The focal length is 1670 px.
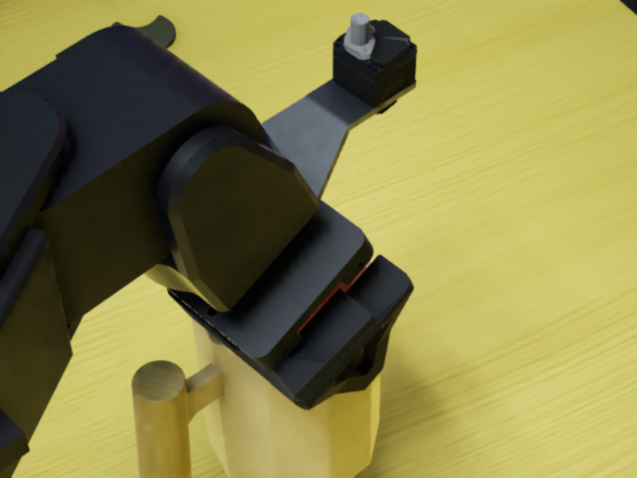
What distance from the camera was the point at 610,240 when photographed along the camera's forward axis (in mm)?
941

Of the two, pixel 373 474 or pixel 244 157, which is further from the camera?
pixel 373 474

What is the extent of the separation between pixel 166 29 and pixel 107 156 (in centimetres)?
54.3

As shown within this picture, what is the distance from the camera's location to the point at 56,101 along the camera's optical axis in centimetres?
56.5

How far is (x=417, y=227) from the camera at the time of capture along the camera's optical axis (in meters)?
0.95

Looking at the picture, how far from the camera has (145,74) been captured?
57.3cm

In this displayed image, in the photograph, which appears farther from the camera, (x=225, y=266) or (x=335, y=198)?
(x=335, y=198)

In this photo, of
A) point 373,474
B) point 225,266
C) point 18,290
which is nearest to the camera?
point 18,290

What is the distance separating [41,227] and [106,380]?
13.68 inches

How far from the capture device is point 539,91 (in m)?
1.03

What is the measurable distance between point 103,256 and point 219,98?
0.219ft

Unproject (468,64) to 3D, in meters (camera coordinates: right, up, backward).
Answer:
(0.095, 0.110, -1.054)

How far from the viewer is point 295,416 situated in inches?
28.41

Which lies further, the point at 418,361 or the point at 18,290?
the point at 418,361

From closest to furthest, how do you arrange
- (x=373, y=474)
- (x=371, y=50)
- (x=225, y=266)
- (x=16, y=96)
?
(x=16, y=96) → (x=225, y=266) → (x=371, y=50) → (x=373, y=474)

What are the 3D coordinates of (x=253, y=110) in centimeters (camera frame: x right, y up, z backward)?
(-4.0, 7.9, -102.5)

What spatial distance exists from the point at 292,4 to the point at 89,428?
1.207 ft

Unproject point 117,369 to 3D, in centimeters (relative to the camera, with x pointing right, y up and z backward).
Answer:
(-10.6, -6.9, -87.8)

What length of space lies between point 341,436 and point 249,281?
0.480 ft

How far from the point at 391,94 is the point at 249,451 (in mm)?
181

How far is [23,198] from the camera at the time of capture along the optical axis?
0.52m

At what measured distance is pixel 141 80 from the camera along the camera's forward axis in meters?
0.57

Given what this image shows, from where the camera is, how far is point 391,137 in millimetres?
1005
